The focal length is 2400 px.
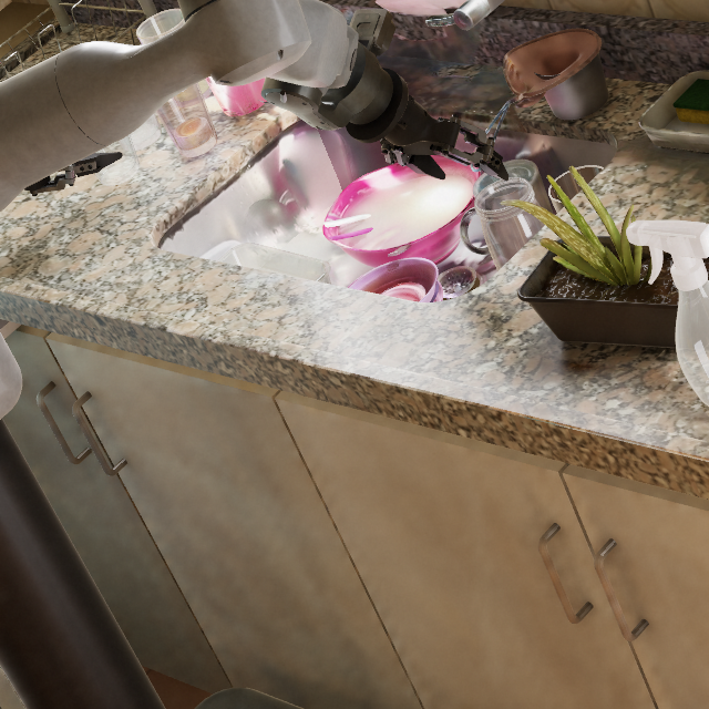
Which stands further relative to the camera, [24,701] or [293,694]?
[293,694]

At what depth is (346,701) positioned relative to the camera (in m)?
3.054

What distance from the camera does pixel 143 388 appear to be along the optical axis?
2863 millimetres

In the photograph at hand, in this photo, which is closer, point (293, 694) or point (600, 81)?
point (600, 81)

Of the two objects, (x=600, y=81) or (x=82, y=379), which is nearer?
(x=600, y=81)

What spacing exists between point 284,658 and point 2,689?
364 mm

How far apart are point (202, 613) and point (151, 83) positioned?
134.1 cm

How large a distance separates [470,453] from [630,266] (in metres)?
0.302

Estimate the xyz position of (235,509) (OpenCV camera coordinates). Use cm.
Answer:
(-14.4, 18.7, 290.7)

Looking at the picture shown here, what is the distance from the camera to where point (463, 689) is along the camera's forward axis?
280.8 cm

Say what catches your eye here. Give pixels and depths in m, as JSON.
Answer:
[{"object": "dark planter tray", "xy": [614, 275], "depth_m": 2.276}]

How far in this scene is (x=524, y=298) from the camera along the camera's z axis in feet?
7.543

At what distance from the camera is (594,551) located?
2.412 m

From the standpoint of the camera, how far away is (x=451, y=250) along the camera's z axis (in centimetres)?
279.7

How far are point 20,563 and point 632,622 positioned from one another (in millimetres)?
625

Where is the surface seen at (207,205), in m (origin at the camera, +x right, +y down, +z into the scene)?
(-0.178, -0.180, 2.911)

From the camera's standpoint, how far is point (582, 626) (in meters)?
2.525

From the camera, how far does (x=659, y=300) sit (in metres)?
2.246
